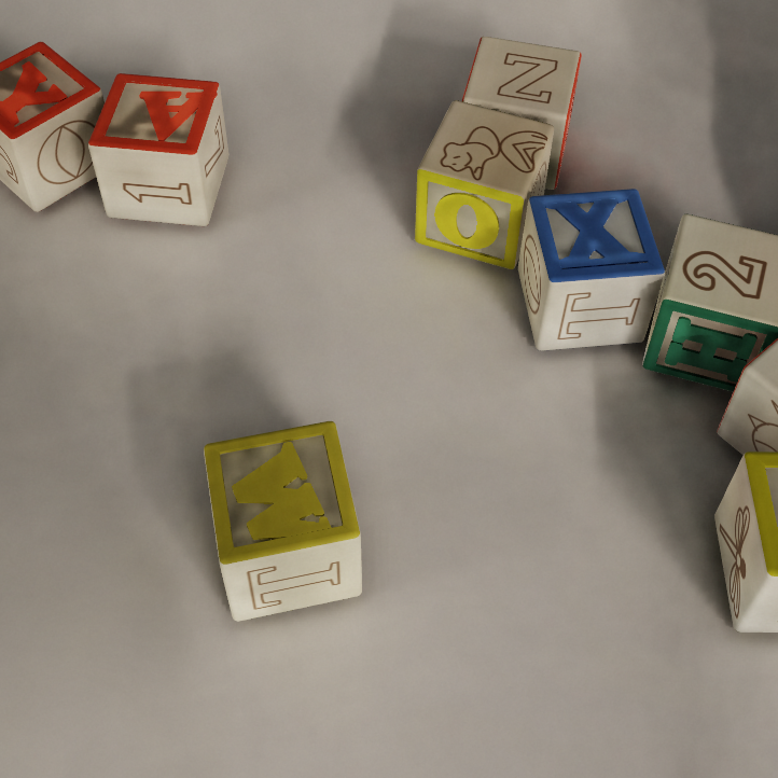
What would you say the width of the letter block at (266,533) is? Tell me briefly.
That'd be about 1.2 inches.

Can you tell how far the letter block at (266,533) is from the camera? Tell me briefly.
Roughly 9.5 inches from the viewpoint.

